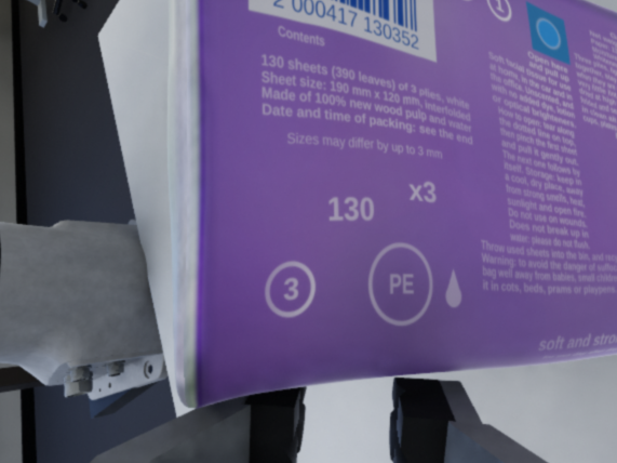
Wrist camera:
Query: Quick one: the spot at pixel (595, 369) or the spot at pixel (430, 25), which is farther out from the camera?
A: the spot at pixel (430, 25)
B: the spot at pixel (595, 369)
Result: B
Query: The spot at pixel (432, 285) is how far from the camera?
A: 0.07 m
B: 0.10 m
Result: A
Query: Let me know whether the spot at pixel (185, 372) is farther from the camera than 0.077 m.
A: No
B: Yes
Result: A
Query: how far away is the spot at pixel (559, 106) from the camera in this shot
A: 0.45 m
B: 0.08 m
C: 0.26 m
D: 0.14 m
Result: B
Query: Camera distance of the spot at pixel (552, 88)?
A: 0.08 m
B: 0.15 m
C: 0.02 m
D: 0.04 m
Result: A
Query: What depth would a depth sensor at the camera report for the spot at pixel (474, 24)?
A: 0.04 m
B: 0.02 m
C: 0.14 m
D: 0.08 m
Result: D
